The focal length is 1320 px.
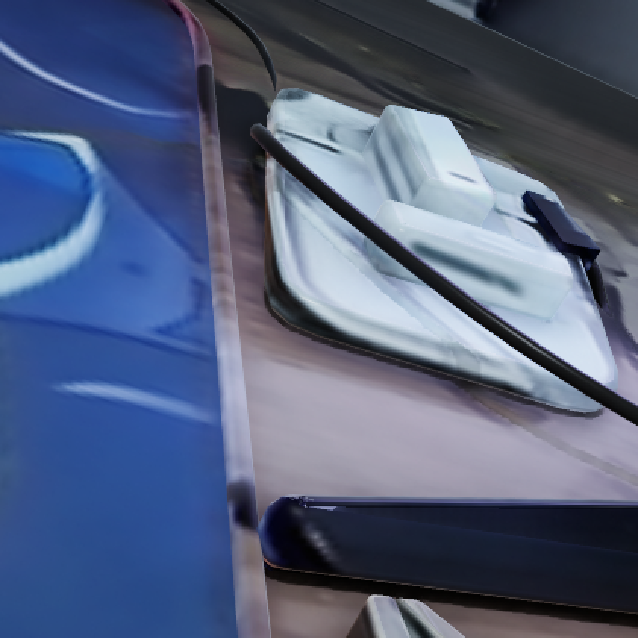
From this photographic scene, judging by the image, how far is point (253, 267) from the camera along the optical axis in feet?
0.836

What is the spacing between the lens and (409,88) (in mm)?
390

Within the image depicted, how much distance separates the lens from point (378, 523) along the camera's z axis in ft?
0.589

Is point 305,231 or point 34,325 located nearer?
point 34,325

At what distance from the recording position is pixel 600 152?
0.415m

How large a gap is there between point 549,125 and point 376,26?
6.5 centimetres

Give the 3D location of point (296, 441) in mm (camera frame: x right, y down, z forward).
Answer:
(-4, 20, 211)

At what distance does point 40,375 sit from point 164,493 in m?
0.027

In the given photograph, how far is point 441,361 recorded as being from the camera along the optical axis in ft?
0.804

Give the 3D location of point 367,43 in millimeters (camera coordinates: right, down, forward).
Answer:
(15, -86, 411)

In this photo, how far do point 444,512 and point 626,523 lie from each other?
0.114 ft

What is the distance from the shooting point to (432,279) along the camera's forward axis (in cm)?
23.8

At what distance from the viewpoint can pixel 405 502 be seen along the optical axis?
0.608 ft

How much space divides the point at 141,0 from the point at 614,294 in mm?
143

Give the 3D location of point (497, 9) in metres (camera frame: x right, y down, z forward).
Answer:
(0.056, -0.097, 0.416)

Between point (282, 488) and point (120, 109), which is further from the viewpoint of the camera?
point (120, 109)

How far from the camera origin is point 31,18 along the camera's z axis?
30.4cm

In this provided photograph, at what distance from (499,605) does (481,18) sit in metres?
0.261

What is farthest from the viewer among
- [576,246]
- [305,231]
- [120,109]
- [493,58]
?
[493,58]

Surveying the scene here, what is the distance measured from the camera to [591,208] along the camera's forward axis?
0.366 m

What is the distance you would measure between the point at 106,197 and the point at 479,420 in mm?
80

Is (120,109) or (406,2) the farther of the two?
(406,2)

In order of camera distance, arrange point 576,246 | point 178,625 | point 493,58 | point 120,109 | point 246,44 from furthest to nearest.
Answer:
point 493,58
point 246,44
point 576,246
point 120,109
point 178,625
